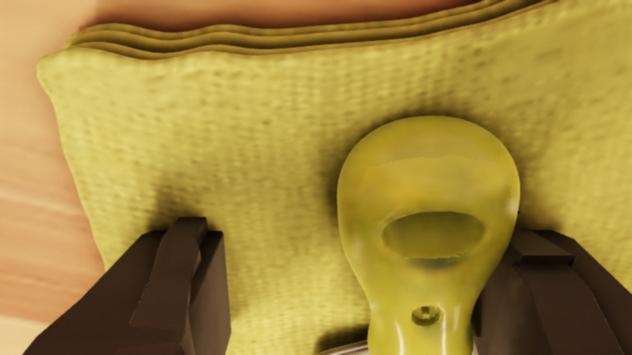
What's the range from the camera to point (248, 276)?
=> 3.6 in
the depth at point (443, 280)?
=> 3.0 in
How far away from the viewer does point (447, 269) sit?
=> 2.9 in
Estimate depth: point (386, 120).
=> 2.9 in
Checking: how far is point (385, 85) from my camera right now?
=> 2.8 in
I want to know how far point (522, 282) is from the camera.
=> 2.8 in
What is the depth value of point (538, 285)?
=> 2.7 in
